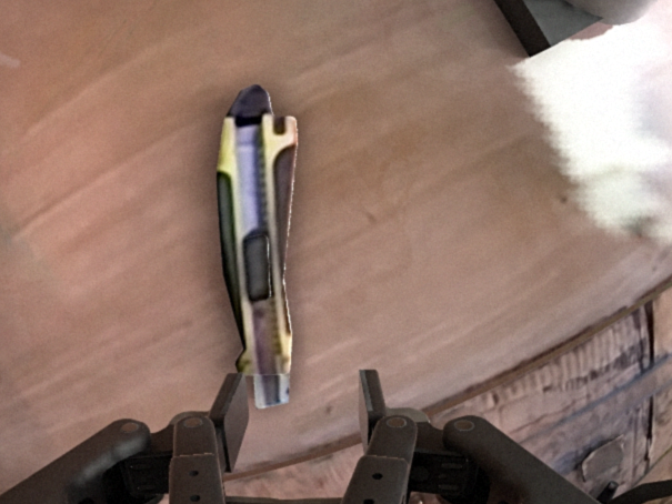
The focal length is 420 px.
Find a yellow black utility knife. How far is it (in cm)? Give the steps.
Position in the image: (267, 201)
Edges: (250, 375), (258, 84)
Span in pixels = √((258 - 250)² + (375 - 84)²) = 291 px
Real span ≈ 13.7 cm
Depth = focal length · real span / span in pixels = 420 · 13.7 / 291 = 19.8 cm
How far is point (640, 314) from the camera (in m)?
0.22
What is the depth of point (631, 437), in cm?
23.1
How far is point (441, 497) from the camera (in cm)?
10.3
